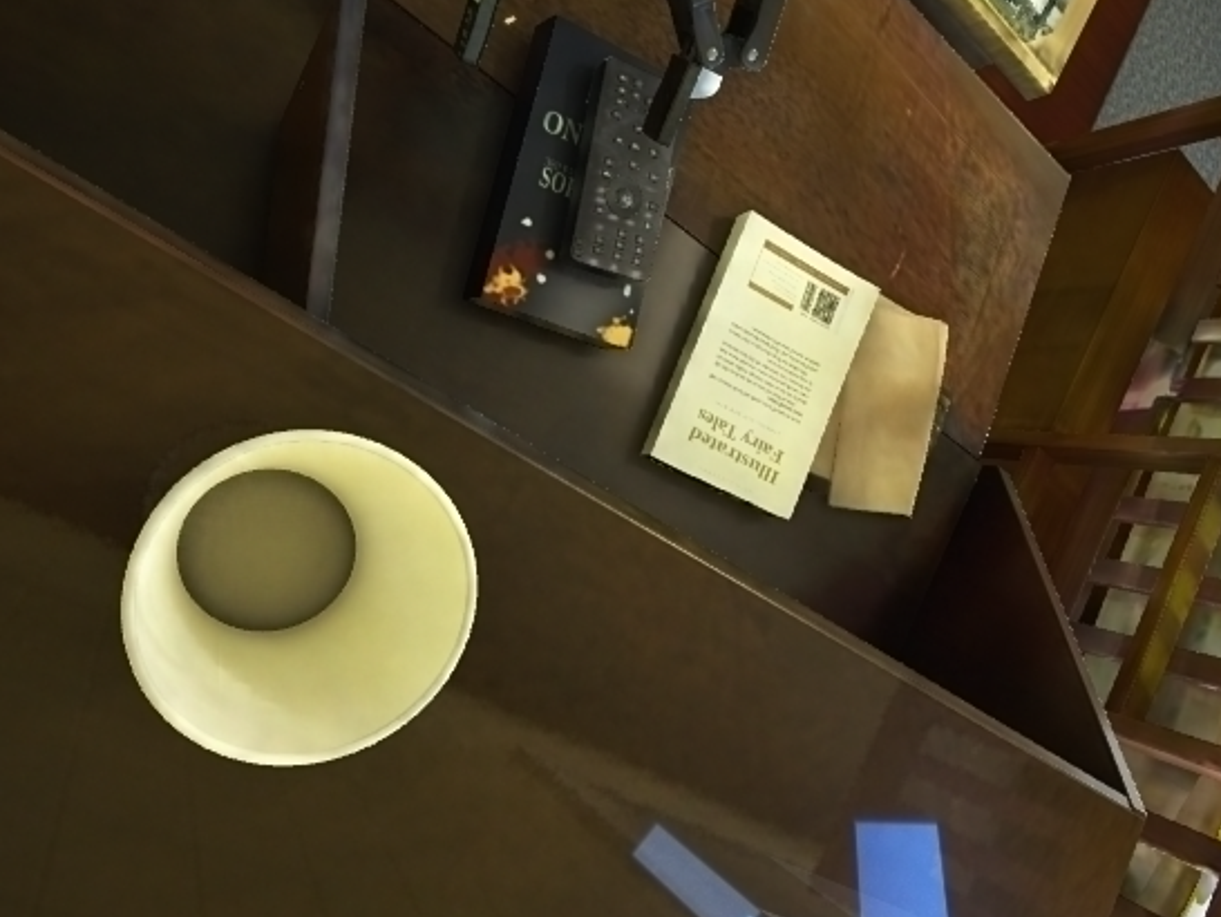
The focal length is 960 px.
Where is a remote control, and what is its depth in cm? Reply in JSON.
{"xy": [595, 222], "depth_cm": 62.0}
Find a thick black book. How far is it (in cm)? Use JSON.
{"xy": [542, 177], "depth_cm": 62.5}
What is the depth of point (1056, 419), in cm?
161.2
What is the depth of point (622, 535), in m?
0.425
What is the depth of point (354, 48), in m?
0.381
